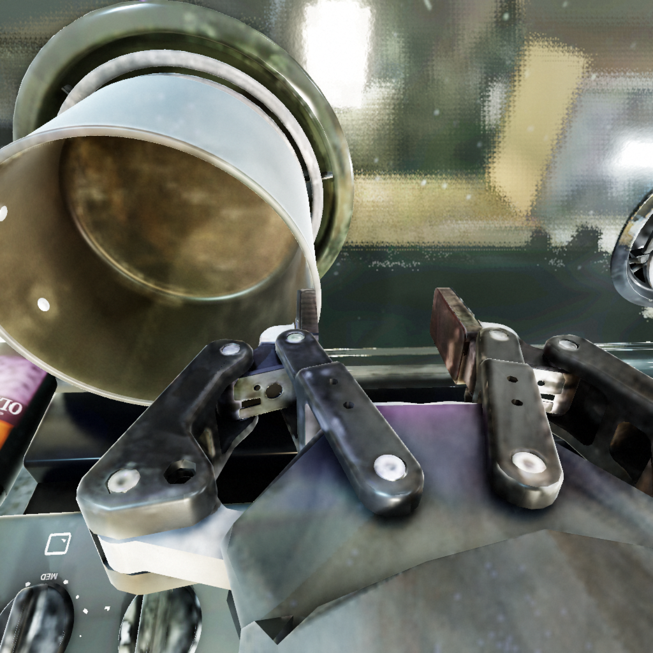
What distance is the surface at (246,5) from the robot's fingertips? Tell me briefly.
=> 196 mm away.
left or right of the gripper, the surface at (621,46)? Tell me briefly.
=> Going by the photo, right.
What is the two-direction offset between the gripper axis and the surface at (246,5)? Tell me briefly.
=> Shift 58 mm left and 124 mm up.
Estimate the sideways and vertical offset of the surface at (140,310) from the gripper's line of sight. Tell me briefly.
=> You'd go 157 mm left and 65 mm down.
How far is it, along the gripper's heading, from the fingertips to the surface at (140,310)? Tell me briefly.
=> About 137 mm.
